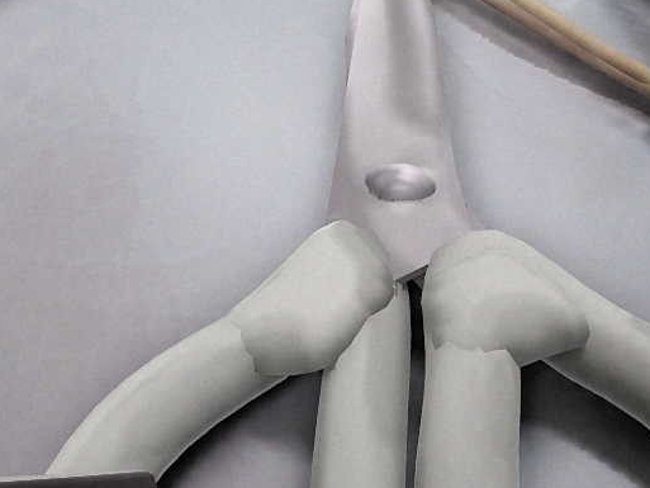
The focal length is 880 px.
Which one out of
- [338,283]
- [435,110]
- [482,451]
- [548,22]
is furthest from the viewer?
[548,22]

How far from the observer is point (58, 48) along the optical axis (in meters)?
0.17

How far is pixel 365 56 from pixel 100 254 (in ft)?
0.17

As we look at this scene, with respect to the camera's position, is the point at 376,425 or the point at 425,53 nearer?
the point at 376,425

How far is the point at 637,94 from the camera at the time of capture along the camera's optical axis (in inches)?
5.88

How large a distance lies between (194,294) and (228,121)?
0.04m

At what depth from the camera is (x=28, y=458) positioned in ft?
0.38

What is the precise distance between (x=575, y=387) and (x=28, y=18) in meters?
0.12

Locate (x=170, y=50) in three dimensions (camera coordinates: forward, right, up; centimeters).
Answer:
(16.5, -2.8, 3.5)

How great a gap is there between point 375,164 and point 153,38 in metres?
0.06

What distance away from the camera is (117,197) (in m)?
0.14

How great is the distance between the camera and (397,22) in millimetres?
144

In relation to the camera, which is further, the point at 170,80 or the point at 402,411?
the point at 170,80

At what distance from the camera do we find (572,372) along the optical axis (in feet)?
0.35

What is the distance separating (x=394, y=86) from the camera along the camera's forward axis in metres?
0.13

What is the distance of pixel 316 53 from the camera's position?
6.37 inches

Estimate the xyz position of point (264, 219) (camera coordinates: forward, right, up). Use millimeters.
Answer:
(137, -9, 4)
